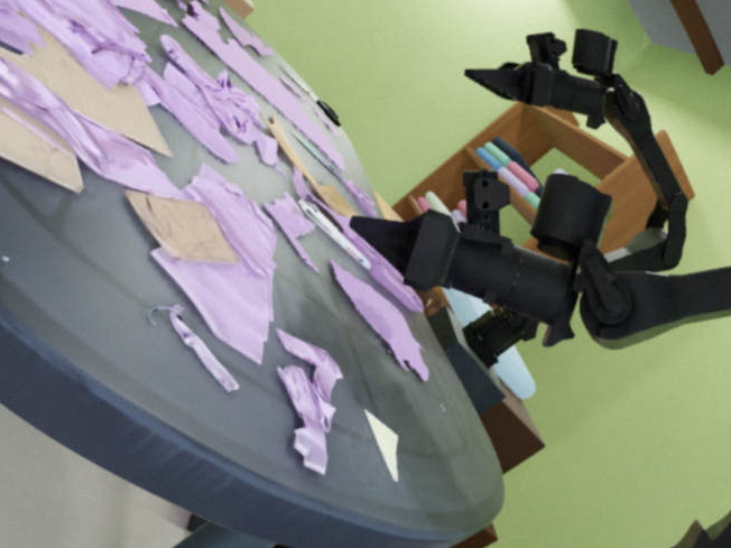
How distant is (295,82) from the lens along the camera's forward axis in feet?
4.137

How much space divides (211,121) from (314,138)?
1.439 ft

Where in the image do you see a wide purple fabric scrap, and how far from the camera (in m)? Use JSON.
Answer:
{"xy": [236, 317], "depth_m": 0.318}

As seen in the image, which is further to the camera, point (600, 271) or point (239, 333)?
point (600, 271)

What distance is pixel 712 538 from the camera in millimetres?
352

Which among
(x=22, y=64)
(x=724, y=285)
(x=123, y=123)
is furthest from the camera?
(x=724, y=285)

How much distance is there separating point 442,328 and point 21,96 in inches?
30.42

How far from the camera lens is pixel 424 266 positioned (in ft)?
1.398

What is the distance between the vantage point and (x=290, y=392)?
0.306m

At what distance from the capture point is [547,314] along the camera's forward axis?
47.4 cm

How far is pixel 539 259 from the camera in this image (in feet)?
1.574

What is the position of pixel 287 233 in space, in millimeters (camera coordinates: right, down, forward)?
(-73, -38, 524)

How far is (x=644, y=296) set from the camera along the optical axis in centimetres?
42.2

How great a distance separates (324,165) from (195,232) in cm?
60.7

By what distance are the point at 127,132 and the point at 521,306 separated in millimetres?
350

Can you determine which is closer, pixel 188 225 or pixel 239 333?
pixel 239 333

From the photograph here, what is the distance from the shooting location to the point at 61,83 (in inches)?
12.74

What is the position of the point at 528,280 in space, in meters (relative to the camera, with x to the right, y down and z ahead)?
(0.140, 0.004, 0.471)
